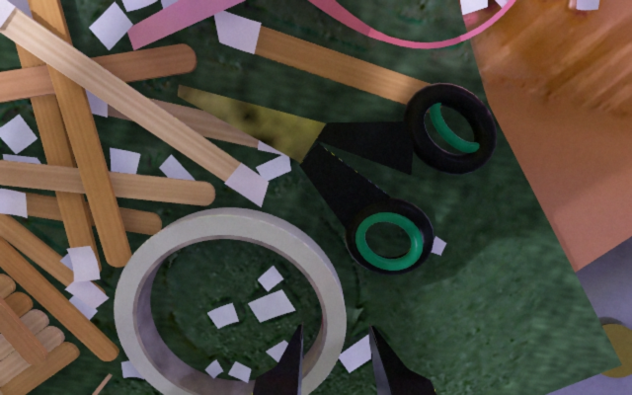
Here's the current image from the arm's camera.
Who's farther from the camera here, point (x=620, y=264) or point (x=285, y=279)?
point (x=620, y=264)
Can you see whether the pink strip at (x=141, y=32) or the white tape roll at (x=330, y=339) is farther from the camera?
the white tape roll
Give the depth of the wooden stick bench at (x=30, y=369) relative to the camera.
13.5 centimetres
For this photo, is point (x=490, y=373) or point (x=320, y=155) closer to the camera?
point (x=320, y=155)
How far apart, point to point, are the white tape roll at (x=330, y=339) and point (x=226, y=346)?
5.0 centimetres
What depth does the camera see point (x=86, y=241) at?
12.1 centimetres
